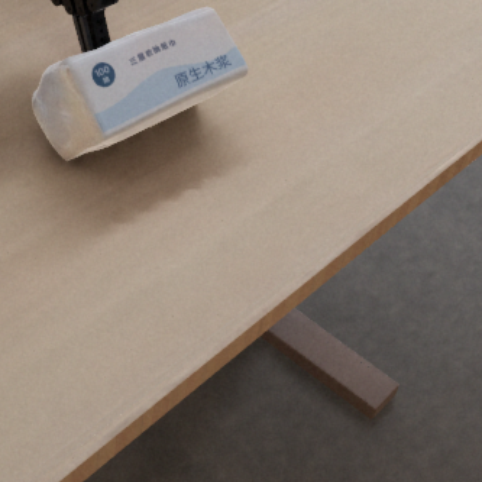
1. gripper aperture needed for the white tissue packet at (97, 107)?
Measured across, the white tissue packet at (97, 107) comes to 7.6 centimetres.
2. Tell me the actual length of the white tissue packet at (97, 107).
At its longest, the white tissue packet at (97, 107) measures roughly 17.5 centimetres.
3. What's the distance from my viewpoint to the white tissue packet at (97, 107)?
Measured from the camera, the white tissue packet at (97, 107) is 84.7 centimetres away.
